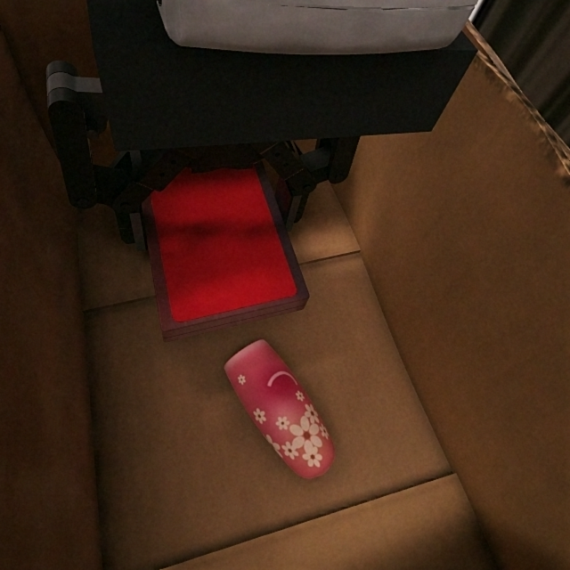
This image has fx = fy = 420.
Operator: Can you tell how far the small pink flowered container is from the camera in centimetres? Round it.
Robot: 22 centimeters
Operator: I'm curious how wide the small pink flowered container is. [centimetres] Round it.
Robot: 3 centimeters
Operator: What's the physical length of the small pink flowered container in centimetres? Round it.
Robot: 8 centimeters
